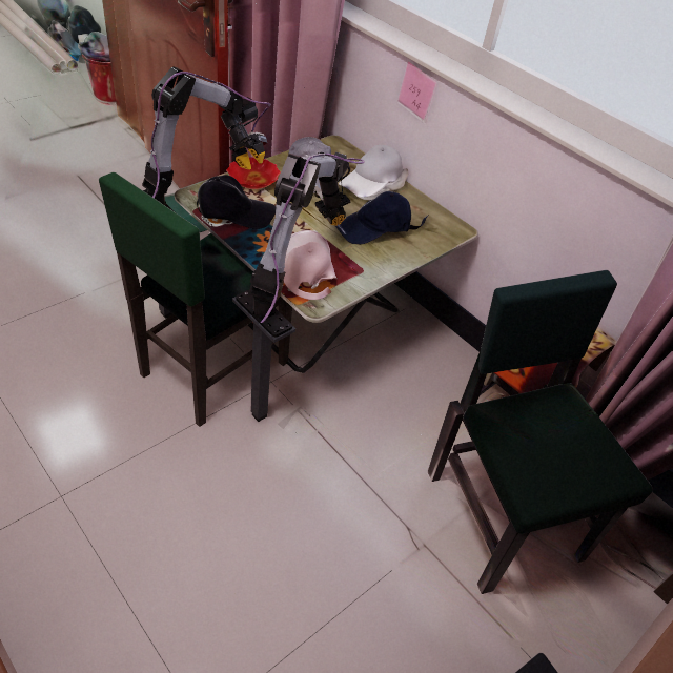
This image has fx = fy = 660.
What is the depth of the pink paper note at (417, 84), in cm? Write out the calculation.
Real size ≈ 14.6 cm
Opposite edges: (409, 110), (422, 71)
Apparent size = √((422 - 409)² + (110 - 71)²) = 41 px
Distance from the camera = focal length × real size / apparent size = 660 × 14.6 / 41 = 235.0 cm
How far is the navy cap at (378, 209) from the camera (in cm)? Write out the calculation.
Real size ≈ 12.8 cm
Opposite edges: (375, 197), (385, 232)
Apparent size = √((385 - 375)² + (232 - 197)²) = 36 px
Distance from the camera = focal length × real size / apparent size = 660 × 12.8 / 36 = 234.7 cm
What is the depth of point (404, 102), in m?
2.421
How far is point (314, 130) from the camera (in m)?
2.681
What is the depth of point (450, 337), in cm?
271.6
